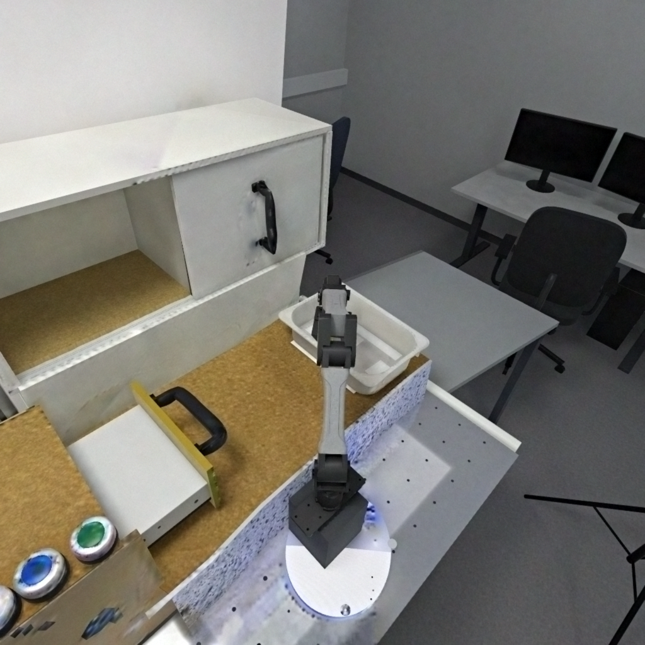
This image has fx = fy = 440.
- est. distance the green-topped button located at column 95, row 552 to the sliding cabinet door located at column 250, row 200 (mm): 878
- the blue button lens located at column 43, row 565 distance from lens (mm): 695
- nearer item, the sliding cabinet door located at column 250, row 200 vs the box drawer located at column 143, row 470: box drawer
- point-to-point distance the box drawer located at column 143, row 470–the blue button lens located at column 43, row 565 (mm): 301
